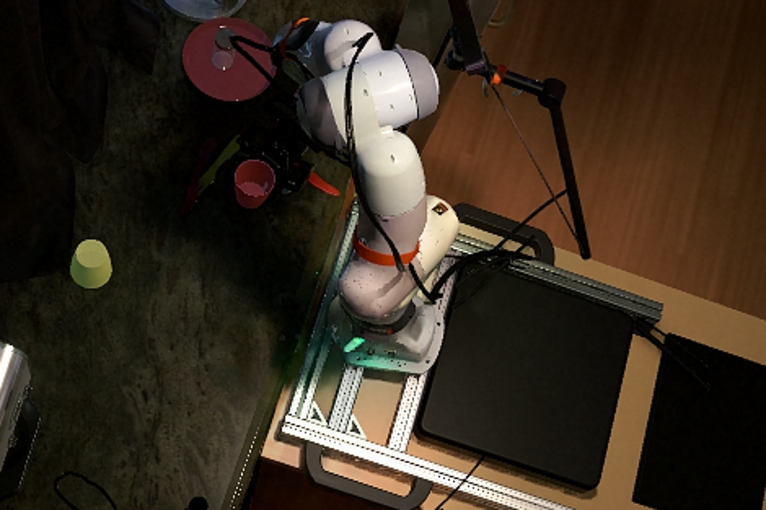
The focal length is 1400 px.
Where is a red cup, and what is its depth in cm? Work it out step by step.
Position in the image: (251, 180)
Edge pixels: (255, 159), (255, 208)
Size in pixels = 208 - 159 = 49 px
Actual size: about 9.2 cm
Depth = focal length * actual size / size in pixels = 1400 * 9.2 / 49 = 262.9 cm
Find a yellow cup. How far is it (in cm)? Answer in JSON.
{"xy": [95, 272], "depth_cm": 252.2}
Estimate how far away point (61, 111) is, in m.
2.515
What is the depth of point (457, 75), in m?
3.319
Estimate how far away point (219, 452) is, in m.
2.523
